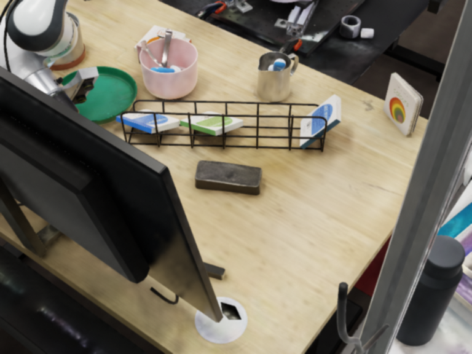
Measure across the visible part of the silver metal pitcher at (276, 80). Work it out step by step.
Physical size ≈ 10.9 cm
Endpoints: (274, 101), (279, 52)
Apparent size = √((279 - 274)² + (101 - 52)²) = 49 px
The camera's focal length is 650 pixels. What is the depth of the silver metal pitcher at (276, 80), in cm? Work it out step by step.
Distance from the camera = focal length × physical size / apparent size = 650 × 10.9 / 49 = 144.6 cm
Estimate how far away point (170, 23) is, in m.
1.634
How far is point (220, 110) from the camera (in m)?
1.415
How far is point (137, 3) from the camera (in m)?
1.690
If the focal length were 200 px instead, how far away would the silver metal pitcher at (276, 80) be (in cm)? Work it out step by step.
Distance from the camera = focal length × physical size / apparent size = 200 × 10.9 / 49 = 44.5 cm
